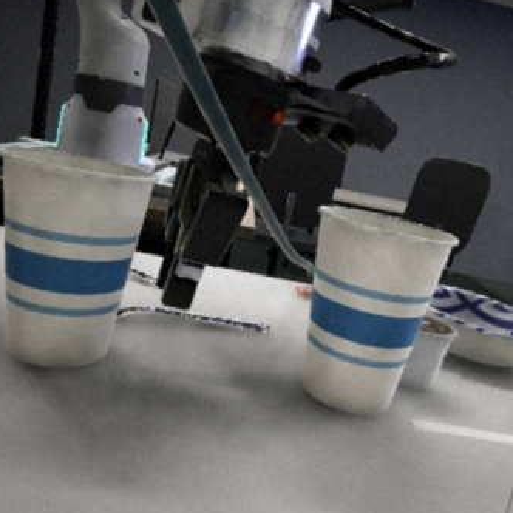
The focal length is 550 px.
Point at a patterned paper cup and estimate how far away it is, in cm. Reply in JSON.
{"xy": [368, 332], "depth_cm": 31.7}
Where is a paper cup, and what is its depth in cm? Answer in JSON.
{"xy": [47, 207], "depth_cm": 28.3}
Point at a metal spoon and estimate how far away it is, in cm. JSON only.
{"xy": [261, 329], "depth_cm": 43.8}
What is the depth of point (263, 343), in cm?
41.7
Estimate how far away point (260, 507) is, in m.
0.233
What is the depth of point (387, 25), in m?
0.522
